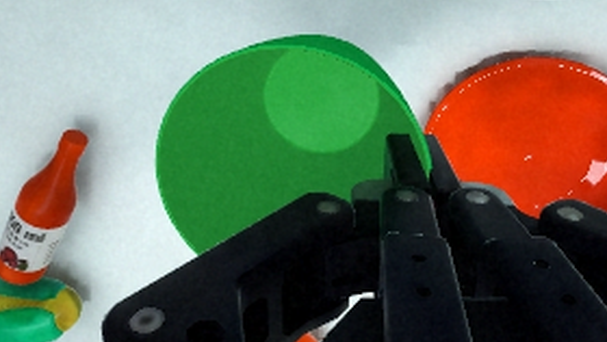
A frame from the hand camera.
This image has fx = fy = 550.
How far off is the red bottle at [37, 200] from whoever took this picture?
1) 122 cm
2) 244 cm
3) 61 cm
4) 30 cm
4
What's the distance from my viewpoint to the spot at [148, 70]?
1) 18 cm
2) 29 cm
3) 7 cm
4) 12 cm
2
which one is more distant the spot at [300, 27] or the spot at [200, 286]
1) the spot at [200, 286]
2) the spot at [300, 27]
2
